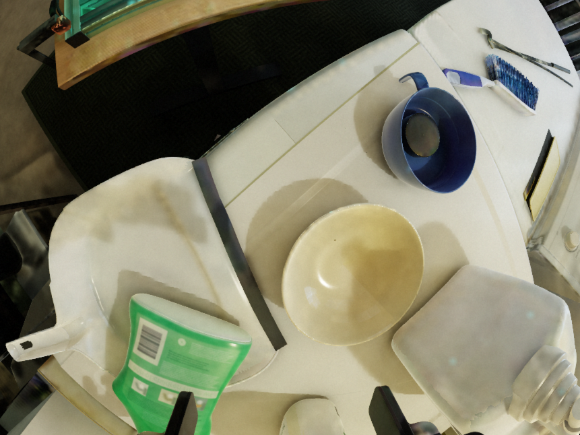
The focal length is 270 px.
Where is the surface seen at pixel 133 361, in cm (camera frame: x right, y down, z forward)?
(-14.0, 13.6, 19.0)

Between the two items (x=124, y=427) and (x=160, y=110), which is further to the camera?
(x=160, y=110)

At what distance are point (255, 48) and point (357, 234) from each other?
1262 millimetres

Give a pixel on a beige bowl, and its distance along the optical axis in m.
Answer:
[339, 303], 0.280 m

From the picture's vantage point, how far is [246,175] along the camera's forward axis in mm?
254

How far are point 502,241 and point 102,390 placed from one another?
25.26 inches

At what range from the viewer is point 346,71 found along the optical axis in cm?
25.3

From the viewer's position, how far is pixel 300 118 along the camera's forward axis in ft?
0.830

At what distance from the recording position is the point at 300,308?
0.253 metres

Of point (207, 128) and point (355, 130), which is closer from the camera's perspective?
point (355, 130)

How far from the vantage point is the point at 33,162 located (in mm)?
1035

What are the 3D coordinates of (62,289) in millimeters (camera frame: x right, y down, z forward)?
(-227, 77, 194)

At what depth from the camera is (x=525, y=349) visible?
0.151 m

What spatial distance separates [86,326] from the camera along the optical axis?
216mm

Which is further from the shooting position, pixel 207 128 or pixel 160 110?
pixel 207 128

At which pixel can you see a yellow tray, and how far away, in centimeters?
[537,203], 43.9 centimeters

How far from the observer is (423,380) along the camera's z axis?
0.714ft

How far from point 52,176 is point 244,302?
156.5cm

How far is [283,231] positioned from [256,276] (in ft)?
0.182
